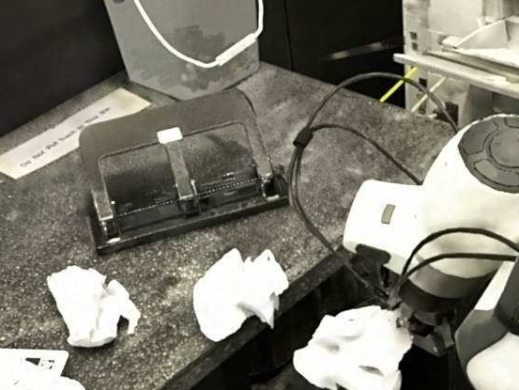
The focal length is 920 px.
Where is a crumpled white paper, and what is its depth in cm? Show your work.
Location: (345, 344)
Opposite edges: (313, 335), (401, 359)
Apparent size = √((401 - 313)² + (359 - 335)²) = 91 px
Real size ≈ 9.3 cm
Depth = focal length × real size / apparent size = 920 × 9.3 / 91 = 94.0 cm
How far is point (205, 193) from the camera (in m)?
1.193
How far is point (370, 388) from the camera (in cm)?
92.1
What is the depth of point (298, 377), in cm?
126.5
